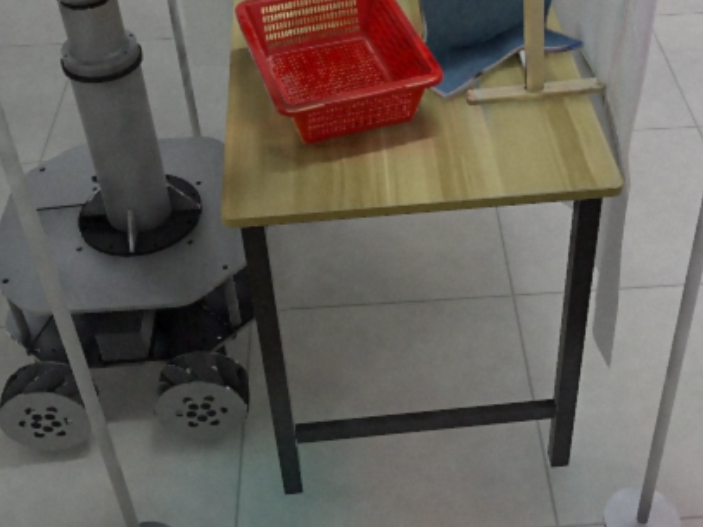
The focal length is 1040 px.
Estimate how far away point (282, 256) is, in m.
2.518
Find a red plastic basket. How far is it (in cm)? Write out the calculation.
Position in the image: (384, 40)
Opposite edges: (260, 75), (421, 39)
Span in the image = sqrt((421 - 260)**2 + (75 - 39)**2) = 165 px
Actual span ~ 26.7 cm
Distance = focal length * actual span / span in the image = 1040 * 26.7 / 165 = 168.3 cm
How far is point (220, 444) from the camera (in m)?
2.097
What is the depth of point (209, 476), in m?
2.041
